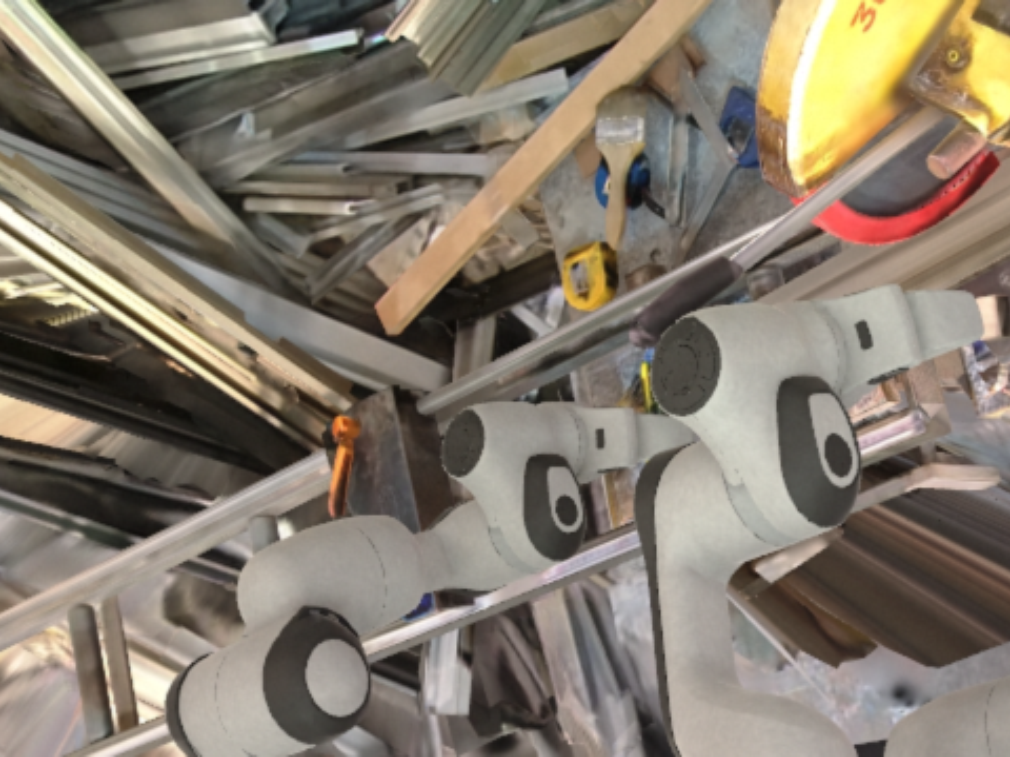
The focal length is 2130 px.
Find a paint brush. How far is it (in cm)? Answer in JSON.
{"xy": [621, 125], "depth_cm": 239.7}
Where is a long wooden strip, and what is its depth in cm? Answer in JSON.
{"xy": [657, 36], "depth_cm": 237.7}
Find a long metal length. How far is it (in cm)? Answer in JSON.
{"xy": [457, 688], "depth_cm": 293.8}
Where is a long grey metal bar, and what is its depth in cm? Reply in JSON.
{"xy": [102, 587], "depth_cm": 301.0}
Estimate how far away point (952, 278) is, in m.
2.027
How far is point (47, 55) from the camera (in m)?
2.510
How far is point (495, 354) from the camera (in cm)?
304.3
